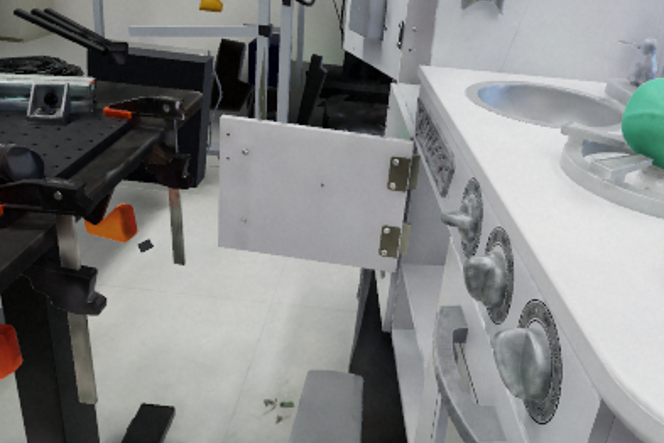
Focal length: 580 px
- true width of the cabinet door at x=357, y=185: 9.4 inches
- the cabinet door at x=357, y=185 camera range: 28.6 inches
